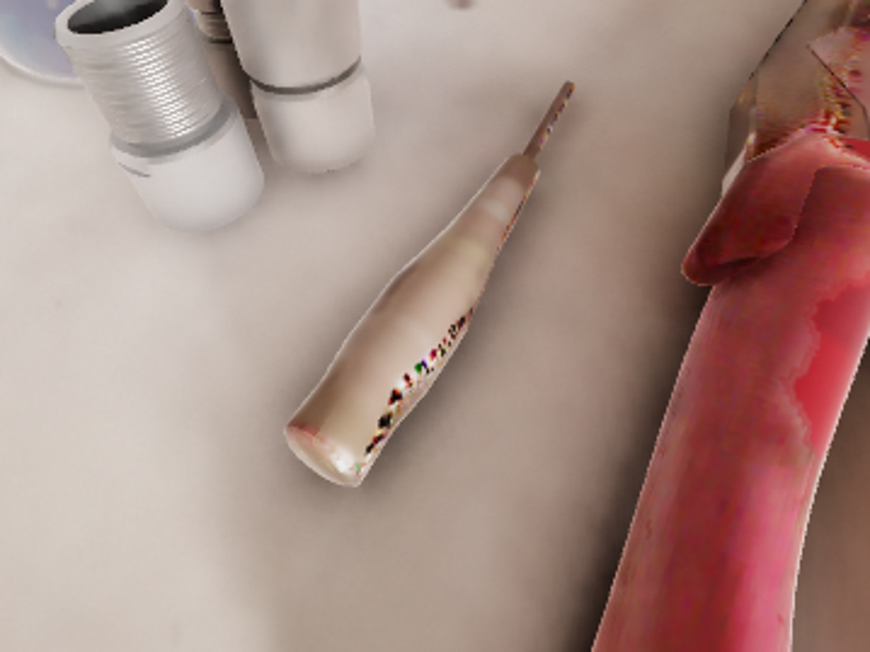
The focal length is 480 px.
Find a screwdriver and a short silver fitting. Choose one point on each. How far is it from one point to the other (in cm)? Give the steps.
Screwdriver: pixel (338, 442), depth ≈ 6.0 cm
Short silver fitting: pixel (153, 49), depth ≈ 7.7 cm
Gap in the image plane ≈ 6.6 cm
Depth gap = 7.7 - 6.0 = 1.7 cm
Distance = √(gap in the image plane² + depth gap²) = √(6.6² + 1.7²) = 6.8 cm
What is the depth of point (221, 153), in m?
0.093
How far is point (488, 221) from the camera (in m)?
0.086
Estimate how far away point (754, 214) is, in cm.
6.9
